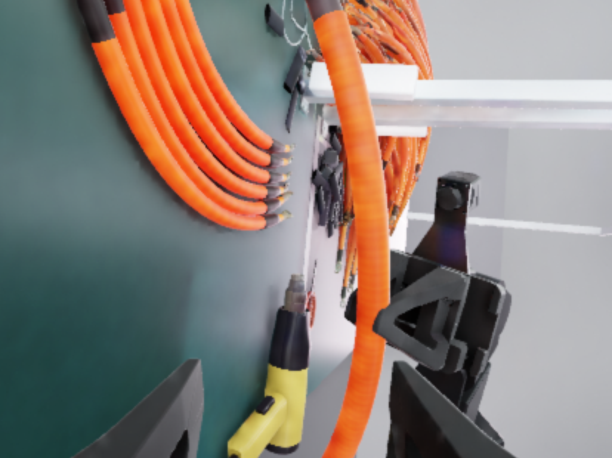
What's the sideways correction so the jaws line up with the orange cable at pixel [368, 297] (cm)? Right 4 centimetres.
does the gripper's pointing line pass within 2 centimetres of point [359, 212]
Reply YES or NO. NO.
Please say if point [405, 306] is on the left or right of the tool. Right.
The orange cable at pixel [368, 297] is how far from the camera (cm)? Roughly 26 centimetres.
Point [359, 212]: how far in front of the fingers, along the direction the hand points (cm)? Roughly 15 centimetres.
Distance the end effector must still advance to draw level with point [405, 306] (cm)? Roughly 15 centimetres.
